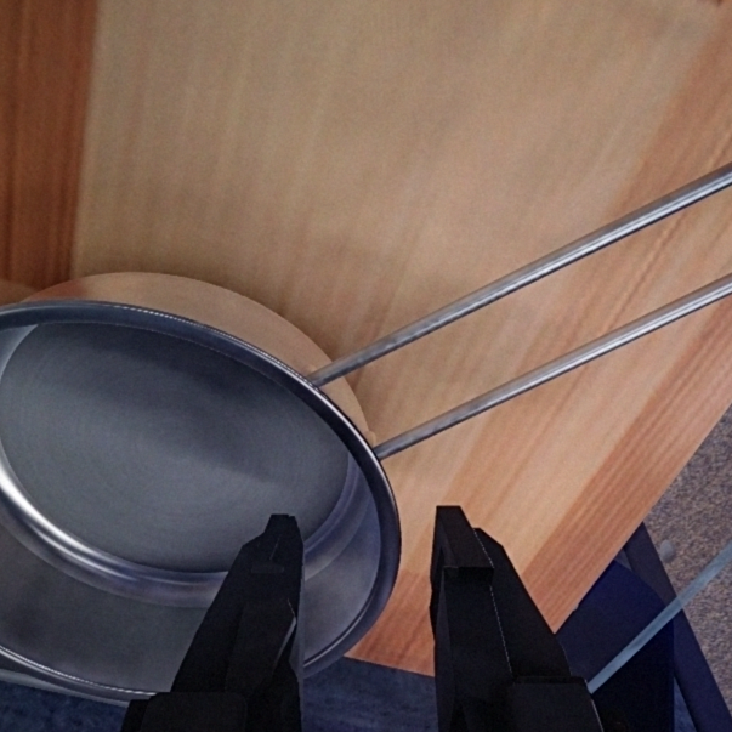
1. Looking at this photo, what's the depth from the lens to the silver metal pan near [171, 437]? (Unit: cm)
Around 13.4 cm
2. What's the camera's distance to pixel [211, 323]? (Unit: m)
Around 0.097 m
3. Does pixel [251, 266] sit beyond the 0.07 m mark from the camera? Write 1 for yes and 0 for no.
1
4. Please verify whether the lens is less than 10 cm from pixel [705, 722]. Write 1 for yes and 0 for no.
0
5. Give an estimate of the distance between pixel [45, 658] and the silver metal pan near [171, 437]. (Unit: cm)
Around 5.5 cm
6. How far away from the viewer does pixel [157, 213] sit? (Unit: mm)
Around 110 mm
